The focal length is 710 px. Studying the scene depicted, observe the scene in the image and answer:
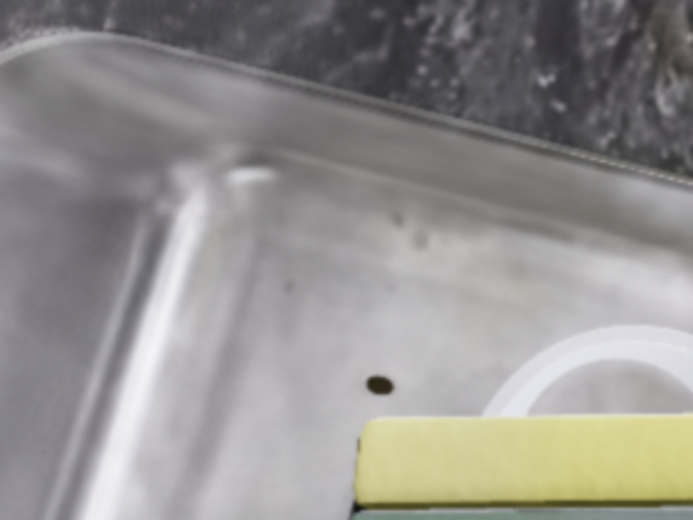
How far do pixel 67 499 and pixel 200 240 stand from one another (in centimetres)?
11.2

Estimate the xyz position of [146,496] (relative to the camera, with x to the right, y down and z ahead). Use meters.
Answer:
(-0.076, 0.100, 0.333)

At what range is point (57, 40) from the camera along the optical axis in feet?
0.68

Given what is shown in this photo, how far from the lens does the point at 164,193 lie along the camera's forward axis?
31.3 centimetres

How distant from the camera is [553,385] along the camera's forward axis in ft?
0.95

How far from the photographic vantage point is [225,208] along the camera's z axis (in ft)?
1.09

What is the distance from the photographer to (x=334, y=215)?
1.055 feet

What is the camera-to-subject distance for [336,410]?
32.0 cm

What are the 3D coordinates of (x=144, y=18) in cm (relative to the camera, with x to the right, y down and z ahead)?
(-4.6, -6.1, 20.0)

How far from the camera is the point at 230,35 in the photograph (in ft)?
0.64

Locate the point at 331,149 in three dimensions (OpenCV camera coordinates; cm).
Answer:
(-0.1, -3.9, 26.1)

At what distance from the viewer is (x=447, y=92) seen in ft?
0.58

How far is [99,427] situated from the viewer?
0.32 meters
